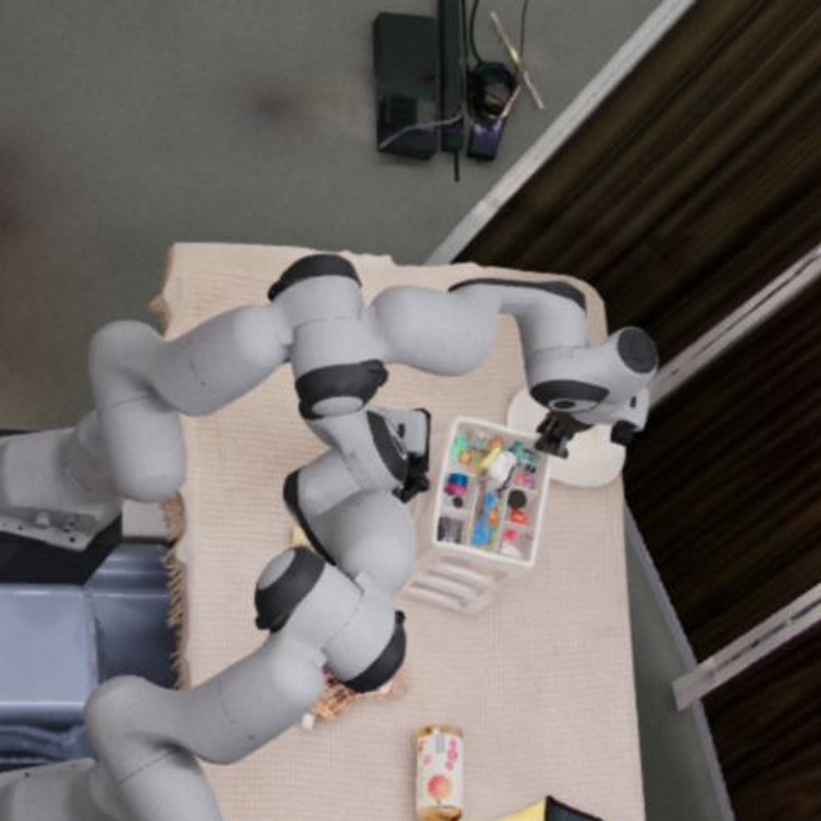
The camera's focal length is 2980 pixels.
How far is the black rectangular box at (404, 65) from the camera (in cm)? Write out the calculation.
Actual span: about 28.7 cm
Endpoints: (402, 13), (408, 157)
Span in the image = sqrt((408 - 402)^2 + (157 - 13)^2) = 144 px
Depth = focal length * actual span / span in the image = 2980 * 28.7 / 144 = 593.9 cm
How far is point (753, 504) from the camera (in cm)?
504.7
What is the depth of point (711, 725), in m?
5.383
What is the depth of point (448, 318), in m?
3.907
